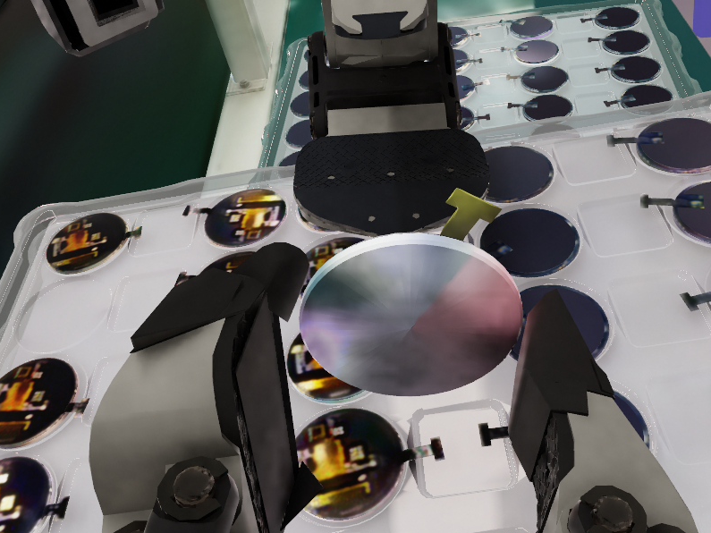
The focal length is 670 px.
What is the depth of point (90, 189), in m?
0.684
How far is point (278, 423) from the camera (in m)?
0.119
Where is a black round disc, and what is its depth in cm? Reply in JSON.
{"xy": [639, 42], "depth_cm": 67.1}
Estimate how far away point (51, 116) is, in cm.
79.7
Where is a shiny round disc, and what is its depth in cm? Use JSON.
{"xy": [462, 306], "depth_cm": 13.3}
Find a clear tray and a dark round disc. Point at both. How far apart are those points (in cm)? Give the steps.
Clear tray: pixel (568, 23), depth ≈ 72.4 cm
Dark round disc: pixel (542, 242), depth ≈ 30.9 cm
Offset across the image ≈ 29.3 cm
Depth offset = 72.4 - 30.9 = 41.5 cm
Distance = √(offset across the image² + depth offset²) = √(29.3² + 41.5²) = 50.8 cm
